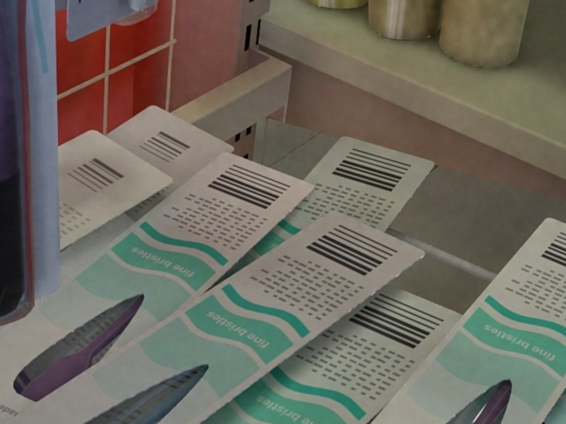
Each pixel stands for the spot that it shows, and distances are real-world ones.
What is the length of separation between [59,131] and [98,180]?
7.91 inches

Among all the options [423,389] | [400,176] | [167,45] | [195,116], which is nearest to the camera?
[423,389]

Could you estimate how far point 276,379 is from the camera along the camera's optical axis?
1.617 ft

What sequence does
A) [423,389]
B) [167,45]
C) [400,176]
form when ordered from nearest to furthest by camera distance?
[423,389], [400,176], [167,45]

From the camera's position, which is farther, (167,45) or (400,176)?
(167,45)

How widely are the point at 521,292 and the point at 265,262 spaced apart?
0.361ft

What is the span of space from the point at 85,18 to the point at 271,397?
16.2 cm

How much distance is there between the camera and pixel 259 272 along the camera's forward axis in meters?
0.530

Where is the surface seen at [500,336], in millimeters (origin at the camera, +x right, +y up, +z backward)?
(89, -51, -513)

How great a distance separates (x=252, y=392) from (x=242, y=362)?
14 millimetres

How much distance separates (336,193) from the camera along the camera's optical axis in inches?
23.86

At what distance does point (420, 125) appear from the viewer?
711 millimetres

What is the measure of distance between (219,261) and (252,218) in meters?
0.036

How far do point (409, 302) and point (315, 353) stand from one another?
52 millimetres

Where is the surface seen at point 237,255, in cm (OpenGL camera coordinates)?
(-2.0, -1.9, -55.8)

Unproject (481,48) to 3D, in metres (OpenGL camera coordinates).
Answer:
(0.112, 0.092, -0.710)

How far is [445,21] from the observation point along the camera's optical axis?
28.33 inches

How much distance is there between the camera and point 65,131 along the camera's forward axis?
77.4 cm

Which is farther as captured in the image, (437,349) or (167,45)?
(167,45)

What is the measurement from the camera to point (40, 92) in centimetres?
32.7

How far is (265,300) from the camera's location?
0.514m

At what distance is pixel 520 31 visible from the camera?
2.345 feet
